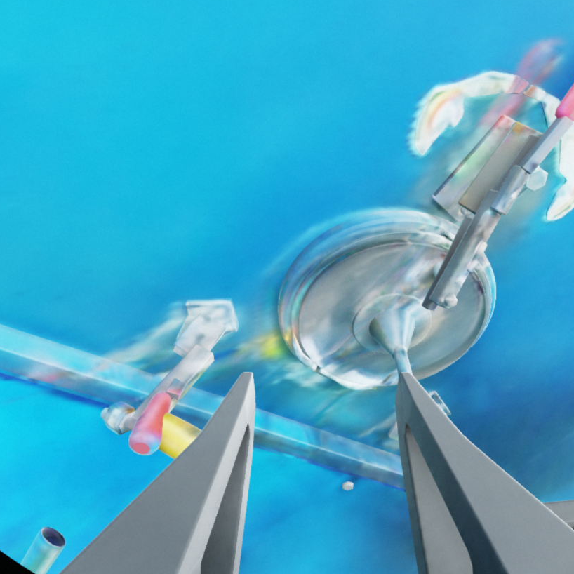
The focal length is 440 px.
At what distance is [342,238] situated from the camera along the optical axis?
0.261 m

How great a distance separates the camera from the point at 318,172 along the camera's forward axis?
0.249m

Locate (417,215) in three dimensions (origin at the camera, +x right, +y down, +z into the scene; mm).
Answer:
(77, -42, 259)

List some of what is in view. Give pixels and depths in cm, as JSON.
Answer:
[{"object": "hollow tube", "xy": [48, 551], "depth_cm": 32.8}, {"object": "metal bracket", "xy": [499, 144], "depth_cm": 22.9}, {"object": "wheel", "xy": [293, 282], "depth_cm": 28.0}]

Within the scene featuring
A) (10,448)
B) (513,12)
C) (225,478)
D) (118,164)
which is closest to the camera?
(225,478)

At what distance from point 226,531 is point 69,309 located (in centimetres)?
23.8

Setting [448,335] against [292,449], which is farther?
[292,449]

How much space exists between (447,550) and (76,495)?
1.278ft

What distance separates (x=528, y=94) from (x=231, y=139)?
0.505 feet

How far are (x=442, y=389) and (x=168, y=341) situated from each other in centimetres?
22.0

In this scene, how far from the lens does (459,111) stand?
0.228 m

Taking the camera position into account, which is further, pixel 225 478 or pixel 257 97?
pixel 257 97

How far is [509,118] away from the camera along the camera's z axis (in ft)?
0.748

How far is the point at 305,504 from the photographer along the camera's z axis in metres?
0.418

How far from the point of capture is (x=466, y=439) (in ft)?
0.320

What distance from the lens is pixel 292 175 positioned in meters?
0.250

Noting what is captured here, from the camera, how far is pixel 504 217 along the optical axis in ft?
0.867

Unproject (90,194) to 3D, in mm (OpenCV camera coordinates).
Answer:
(-111, -52, 258)
